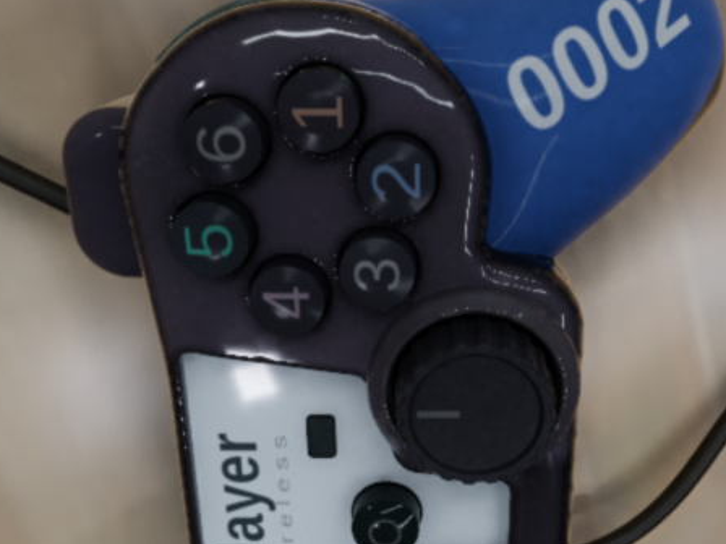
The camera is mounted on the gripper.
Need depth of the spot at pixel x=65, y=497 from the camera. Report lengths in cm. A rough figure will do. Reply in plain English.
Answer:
From the viewpoint of this photo, the spot at pixel x=65, y=497 is 17cm away.
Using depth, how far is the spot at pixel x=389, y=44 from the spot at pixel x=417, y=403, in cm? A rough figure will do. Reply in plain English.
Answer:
Straight-line distance, the spot at pixel x=389, y=44 to the spot at pixel x=417, y=403: 4cm.
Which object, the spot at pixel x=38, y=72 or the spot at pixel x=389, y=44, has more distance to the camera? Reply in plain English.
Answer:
From the camera's viewpoint, the farther of the spot at pixel x=38, y=72 and the spot at pixel x=389, y=44 is the spot at pixel x=38, y=72.
